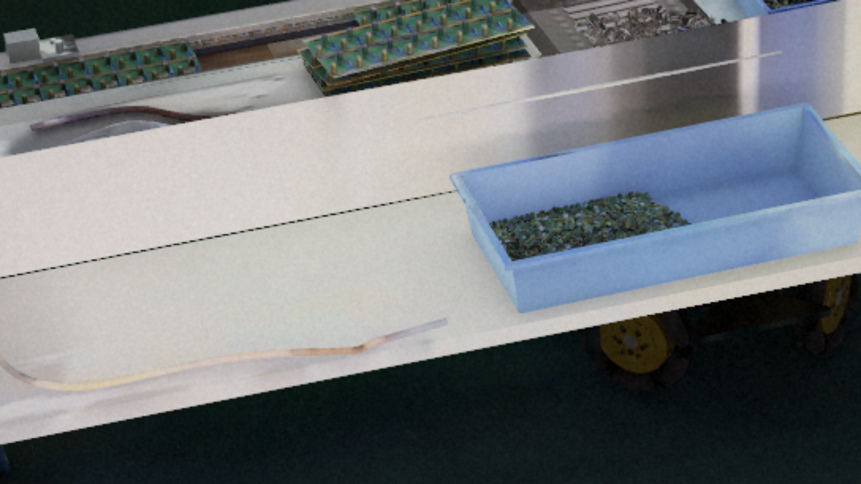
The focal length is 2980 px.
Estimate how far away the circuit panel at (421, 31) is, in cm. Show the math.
Actual span ≈ 23.8 cm
Edge pixels: (318, 58), (517, 8)
Apparent span = √((517 - 318)² + (58 - 8)²) = 205 px
Depth = focal length · actual span / apparent span = 2980 · 23.8 / 205 = 346.0 cm
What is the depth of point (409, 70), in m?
3.36
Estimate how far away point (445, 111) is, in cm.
330.9
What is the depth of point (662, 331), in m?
4.04
